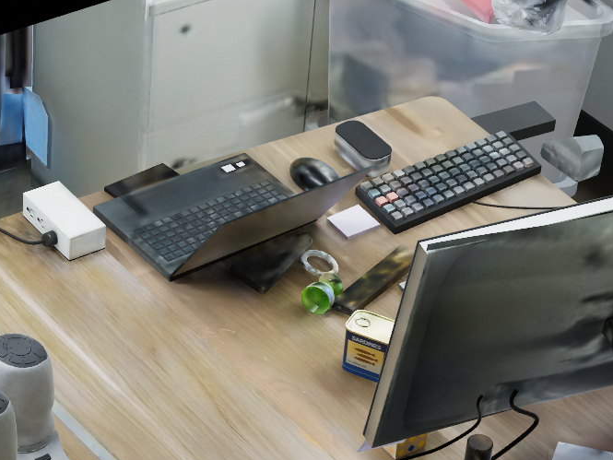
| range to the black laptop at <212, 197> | 12.7 ft |
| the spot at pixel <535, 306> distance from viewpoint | 10.4 ft |
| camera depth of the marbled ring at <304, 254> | 12.4 ft |
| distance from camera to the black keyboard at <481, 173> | 13.1 ft |
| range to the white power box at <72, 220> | 12.1 ft |
